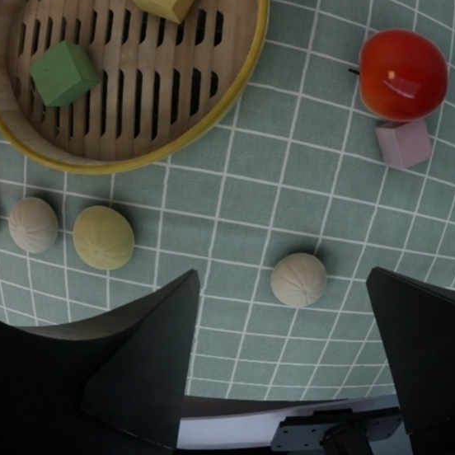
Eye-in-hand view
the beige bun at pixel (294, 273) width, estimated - 1.9 in
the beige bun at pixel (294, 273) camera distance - 10.0 in
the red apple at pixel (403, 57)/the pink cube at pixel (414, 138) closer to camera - The red apple
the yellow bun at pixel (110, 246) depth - 9.1 in
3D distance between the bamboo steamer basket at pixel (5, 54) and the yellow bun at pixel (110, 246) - 7.5 in
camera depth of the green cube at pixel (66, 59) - 6.5 in
